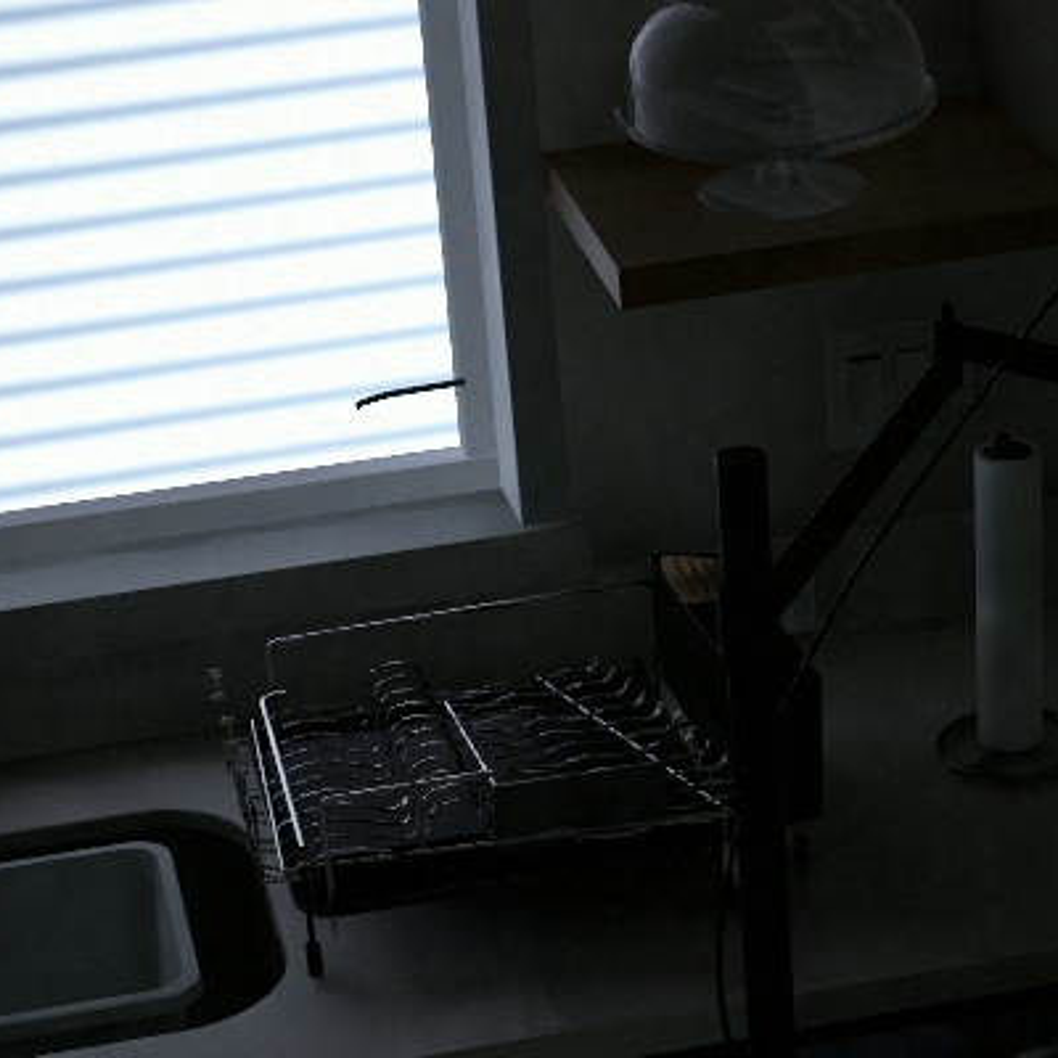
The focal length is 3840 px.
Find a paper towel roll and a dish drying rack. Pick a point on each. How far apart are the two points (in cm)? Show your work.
Paper towel roll: pixel (1009, 662), depth ≈ 346.3 cm
Dish drying rack: pixel (546, 802), depth ≈ 321.9 cm
Difference across the image ≈ 42.8 cm
Depth difference = 346.3 − 321.9 = 24.4 cm
Distance = √(difference across the image² + depth difference²) = √(42.8² + 24.4²) = 49.3 cm
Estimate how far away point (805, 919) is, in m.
3.27
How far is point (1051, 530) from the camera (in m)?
3.78
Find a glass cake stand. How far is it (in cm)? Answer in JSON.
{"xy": [789, 173], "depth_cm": 335.6}
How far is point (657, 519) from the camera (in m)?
3.70
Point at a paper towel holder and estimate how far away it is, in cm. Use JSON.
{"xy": [995, 755], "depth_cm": 350.2}
